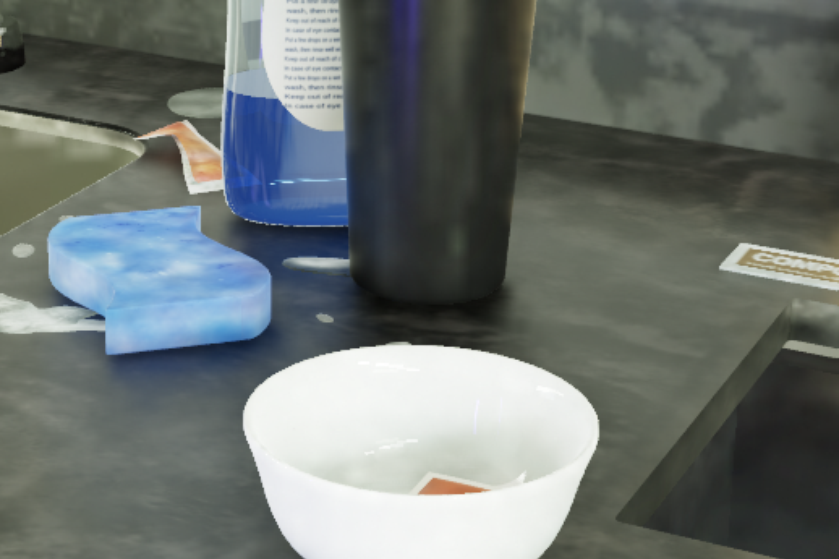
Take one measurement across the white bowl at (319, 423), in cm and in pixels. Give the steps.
True size ≈ 10.5 cm
Opposite edges: (259, 469), (584, 469)
Size in the image = 584 - 259 = 325 px
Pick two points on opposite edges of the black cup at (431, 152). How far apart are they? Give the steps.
True size ≈ 7.4 cm
Opposite edges: (345, 152), (517, 152)
Size in the image = 517 - 345 = 172 px
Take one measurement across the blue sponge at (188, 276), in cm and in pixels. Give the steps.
True size ≈ 9.5 cm
Opposite edges: (56, 289), (266, 269)
Size in the image = sqrt((266 - 56)^2 + (289 - 269)^2) = 211 px
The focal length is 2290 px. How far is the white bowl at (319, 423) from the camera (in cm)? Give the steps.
Depth = focal length * true size / size in the image = 2290 * 10.5 / 325 = 74.0 cm
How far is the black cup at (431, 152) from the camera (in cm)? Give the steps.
Depth = focal length * true size / size in the image = 2290 * 7.4 / 172 = 98.5 cm
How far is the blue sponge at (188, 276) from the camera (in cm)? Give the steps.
Depth = focal length * true size / size in the image = 2290 * 9.5 / 211 = 103.1 cm
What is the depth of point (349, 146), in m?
0.98
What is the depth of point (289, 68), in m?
1.03
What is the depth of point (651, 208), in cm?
110.6
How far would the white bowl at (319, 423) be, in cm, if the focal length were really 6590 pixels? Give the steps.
Depth = focal length * true size / size in the image = 6590 * 10.5 / 325 = 212.9 cm
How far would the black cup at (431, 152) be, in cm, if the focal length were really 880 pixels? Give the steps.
Depth = focal length * true size / size in the image = 880 * 7.4 / 172 = 37.9 cm
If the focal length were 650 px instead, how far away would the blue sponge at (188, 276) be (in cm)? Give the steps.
Depth = focal length * true size / size in the image = 650 * 9.5 / 211 = 29.3 cm
